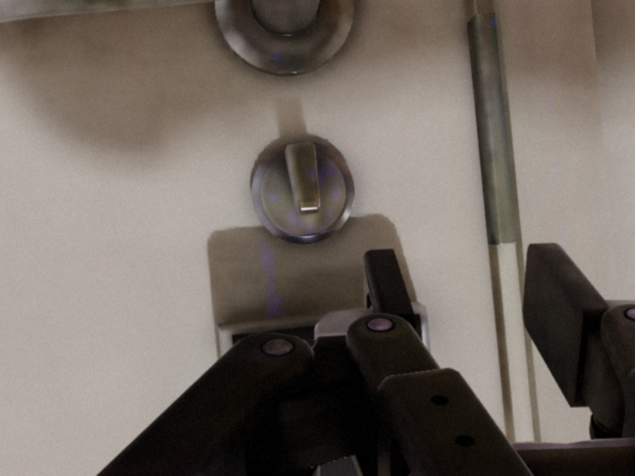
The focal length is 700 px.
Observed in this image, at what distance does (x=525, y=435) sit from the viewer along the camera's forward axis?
0.890 ft

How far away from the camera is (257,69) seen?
0.27 m

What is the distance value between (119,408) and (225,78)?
0.13 metres

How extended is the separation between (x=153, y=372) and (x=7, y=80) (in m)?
0.12

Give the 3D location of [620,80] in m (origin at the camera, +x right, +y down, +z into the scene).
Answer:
(0.119, -0.062, 0.276)

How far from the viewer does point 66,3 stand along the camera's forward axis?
8.07 inches

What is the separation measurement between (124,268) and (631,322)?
0.19m

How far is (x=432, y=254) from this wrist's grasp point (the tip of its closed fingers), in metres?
0.10

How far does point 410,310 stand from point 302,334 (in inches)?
4.02

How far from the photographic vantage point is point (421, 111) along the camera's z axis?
0.893 feet

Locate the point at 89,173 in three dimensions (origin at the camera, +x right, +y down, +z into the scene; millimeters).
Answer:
(-84, -24, 261)

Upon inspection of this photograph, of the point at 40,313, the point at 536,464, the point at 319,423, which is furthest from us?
the point at 40,313

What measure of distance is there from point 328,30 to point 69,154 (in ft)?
0.35

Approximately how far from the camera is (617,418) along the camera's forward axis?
125 millimetres

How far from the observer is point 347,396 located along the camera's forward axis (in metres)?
0.12

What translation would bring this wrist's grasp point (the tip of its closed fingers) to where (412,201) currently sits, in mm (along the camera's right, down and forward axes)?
(3, -25, 102)

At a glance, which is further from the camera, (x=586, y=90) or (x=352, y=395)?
(x=586, y=90)

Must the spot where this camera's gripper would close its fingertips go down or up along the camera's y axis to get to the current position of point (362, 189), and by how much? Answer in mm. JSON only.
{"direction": "up", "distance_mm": 29}

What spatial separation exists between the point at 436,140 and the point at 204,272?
4.02 inches

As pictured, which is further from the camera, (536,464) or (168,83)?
(168,83)

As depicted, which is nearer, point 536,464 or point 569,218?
point 536,464

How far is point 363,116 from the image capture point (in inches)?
10.64

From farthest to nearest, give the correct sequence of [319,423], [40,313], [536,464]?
[40,313]
[319,423]
[536,464]

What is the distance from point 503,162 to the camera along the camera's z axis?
269 millimetres

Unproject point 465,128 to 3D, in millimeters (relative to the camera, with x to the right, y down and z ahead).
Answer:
(58, -43, 274)

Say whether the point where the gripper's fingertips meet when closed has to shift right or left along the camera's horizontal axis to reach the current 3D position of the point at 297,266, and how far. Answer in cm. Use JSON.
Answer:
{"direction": "left", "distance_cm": 4.2}

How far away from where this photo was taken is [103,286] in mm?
261
